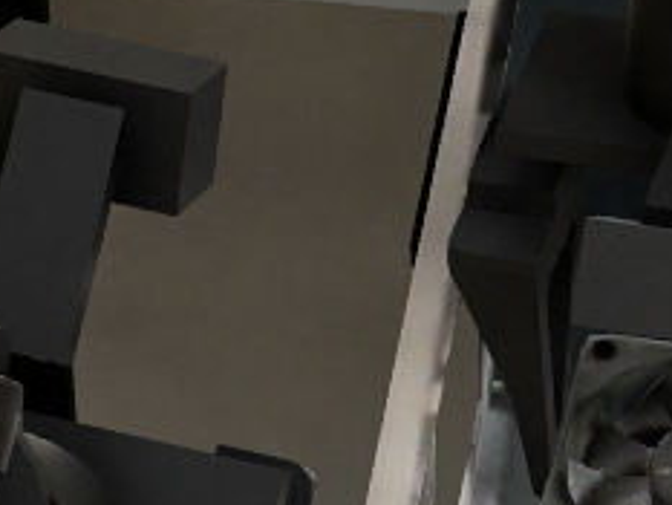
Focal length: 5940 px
In the depth comparison of point (465, 180) and point (105, 85), the closer one is point (105, 85).
From the viewpoint of this photo, point (529, 350) is 51.3 inches away.
Seen from the camera, point (258, 500) lies at a depth of 42.9 inches.
The distance between the camera and point (194, 186) comes out to 43.5 inches.
